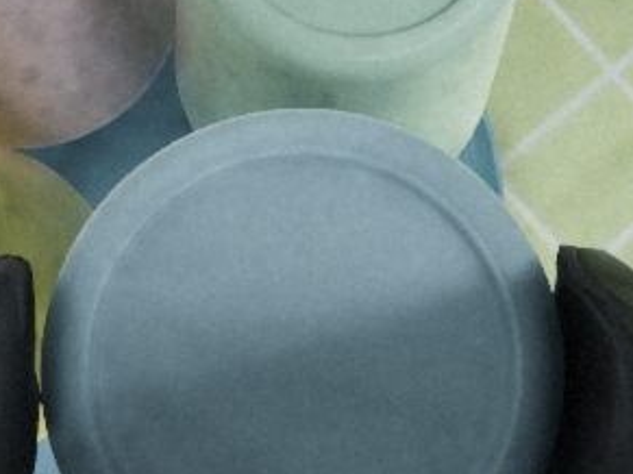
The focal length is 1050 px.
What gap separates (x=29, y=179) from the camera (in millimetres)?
206

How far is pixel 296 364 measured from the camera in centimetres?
11.1

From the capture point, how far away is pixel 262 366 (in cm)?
11.1

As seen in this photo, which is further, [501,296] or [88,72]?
[88,72]

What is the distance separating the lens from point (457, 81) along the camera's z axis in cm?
18.6

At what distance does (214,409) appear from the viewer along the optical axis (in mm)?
111

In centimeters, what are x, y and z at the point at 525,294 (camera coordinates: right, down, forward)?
(2.2, 0.6, 11.1)

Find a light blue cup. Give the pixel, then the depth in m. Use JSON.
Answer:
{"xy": [281, 392], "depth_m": 0.111}

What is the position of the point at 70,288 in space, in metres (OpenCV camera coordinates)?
(-0.026, 0.005, 0.112)

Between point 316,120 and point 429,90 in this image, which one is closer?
point 316,120

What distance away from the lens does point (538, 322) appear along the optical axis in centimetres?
11.1

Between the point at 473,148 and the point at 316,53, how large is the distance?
143mm

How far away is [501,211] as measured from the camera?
0.373ft

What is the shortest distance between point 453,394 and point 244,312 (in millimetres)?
24

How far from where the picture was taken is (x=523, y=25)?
31.2cm

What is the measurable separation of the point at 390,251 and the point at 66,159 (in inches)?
8.05

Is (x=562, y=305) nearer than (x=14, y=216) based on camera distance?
Yes
